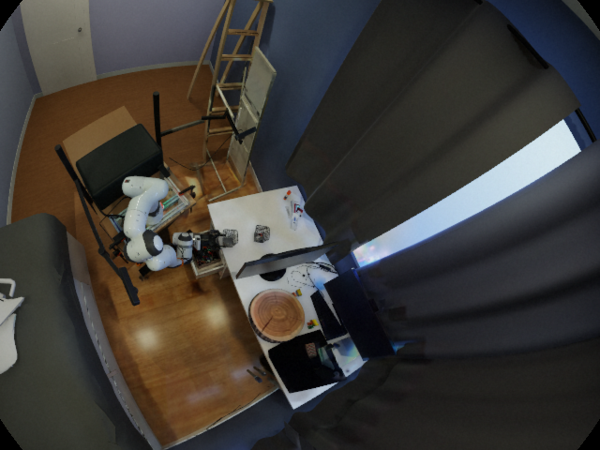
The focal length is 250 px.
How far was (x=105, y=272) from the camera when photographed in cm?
172.9

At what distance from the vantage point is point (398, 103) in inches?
36.25

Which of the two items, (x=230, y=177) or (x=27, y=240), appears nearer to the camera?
(x=27, y=240)

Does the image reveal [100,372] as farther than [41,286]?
Yes

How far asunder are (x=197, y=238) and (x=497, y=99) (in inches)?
65.42

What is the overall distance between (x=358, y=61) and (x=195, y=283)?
2.112m

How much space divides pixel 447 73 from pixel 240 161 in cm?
200.2

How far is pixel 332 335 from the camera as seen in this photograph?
1.606 m

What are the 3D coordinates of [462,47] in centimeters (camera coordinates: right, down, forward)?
(59.3, -64.8, 59.2)

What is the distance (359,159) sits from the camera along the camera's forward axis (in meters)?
1.230

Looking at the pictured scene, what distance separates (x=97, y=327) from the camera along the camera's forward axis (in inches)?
55.04

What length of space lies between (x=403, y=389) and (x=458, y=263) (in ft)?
2.345

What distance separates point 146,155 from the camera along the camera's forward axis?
1317 millimetres

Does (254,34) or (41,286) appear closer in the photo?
(41,286)

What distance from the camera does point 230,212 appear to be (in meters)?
1.686

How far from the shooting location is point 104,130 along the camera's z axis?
1426 mm

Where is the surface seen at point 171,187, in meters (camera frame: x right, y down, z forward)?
(-0.866, -0.255, 1.487)
